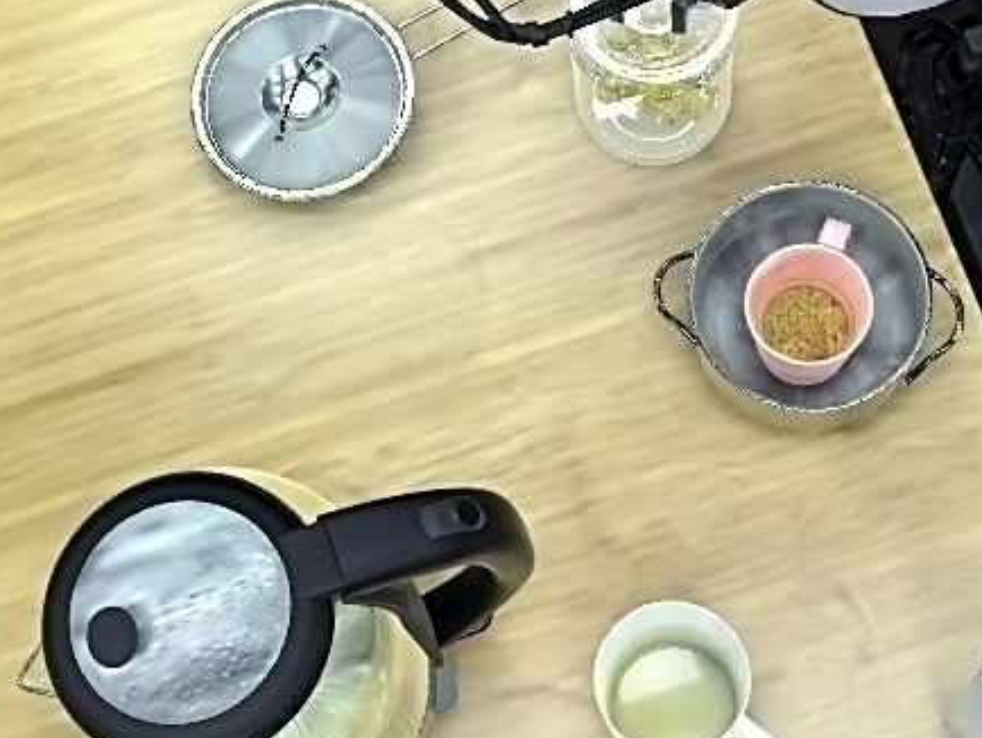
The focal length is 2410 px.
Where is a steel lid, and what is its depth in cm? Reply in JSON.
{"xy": [304, 71], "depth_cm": 127.5}
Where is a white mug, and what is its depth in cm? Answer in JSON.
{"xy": [677, 650], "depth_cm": 118.6}
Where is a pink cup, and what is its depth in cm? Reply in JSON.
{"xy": [817, 263], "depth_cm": 120.2}
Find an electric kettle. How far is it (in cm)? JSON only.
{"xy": [297, 650], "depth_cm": 97.4}
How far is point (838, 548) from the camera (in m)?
1.20
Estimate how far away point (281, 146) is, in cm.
127.6
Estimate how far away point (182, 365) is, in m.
1.27
